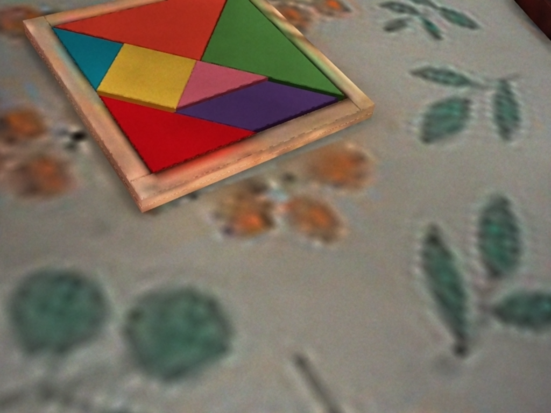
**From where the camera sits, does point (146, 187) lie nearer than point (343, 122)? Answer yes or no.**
yes

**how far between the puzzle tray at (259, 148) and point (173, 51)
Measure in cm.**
6.9

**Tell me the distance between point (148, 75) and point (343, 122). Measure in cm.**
8.9

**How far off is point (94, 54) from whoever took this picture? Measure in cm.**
24.0

